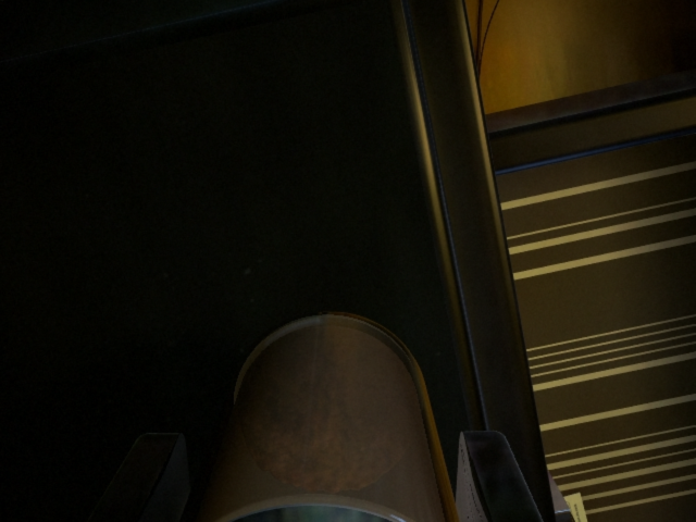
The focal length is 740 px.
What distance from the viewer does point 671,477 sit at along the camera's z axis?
0.421m

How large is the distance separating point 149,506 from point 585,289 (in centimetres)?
34.3

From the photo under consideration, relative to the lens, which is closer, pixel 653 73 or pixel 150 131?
pixel 150 131

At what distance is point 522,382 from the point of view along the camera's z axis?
0.684 feet

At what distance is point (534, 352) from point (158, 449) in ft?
1.076

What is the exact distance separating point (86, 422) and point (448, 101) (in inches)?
5.17

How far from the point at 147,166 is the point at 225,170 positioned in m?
0.020

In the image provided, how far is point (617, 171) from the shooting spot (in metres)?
0.387

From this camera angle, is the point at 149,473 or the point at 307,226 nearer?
the point at 149,473

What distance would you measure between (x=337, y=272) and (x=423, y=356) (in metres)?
0.033

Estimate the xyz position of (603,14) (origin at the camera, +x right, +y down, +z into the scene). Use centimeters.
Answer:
(45.5, -43.9, 132.5)

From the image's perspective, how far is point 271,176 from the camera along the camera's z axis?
0.193 metres

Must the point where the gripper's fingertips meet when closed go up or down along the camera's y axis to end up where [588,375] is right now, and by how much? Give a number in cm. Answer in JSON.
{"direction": "down", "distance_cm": 2.8}

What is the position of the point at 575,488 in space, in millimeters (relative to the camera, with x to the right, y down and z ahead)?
(129, 129, 422)

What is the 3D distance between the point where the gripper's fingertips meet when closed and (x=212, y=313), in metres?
0.091

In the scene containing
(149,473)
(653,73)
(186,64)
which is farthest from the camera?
(653,73)

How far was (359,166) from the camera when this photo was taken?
19.3cm

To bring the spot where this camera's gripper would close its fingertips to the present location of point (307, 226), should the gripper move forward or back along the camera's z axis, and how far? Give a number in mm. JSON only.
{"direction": "forward", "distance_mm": 78}

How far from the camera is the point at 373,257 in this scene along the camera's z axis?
0.647ft

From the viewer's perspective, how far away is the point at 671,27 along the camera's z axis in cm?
133.0

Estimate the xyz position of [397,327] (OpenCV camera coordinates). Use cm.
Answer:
(1.3, 1.8, 20.1)

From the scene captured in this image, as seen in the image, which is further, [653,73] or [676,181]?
[653,73]

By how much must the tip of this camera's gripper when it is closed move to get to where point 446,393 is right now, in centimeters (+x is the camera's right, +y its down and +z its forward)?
(3.1, 0.1, 8.7)

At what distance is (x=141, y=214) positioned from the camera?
19.4 cm

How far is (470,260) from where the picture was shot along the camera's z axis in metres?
0.202

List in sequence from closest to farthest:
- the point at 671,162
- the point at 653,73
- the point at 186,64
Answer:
the point at 186,64, the point at 671,162, the point at 653,73

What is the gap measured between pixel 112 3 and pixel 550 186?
0.261 meters
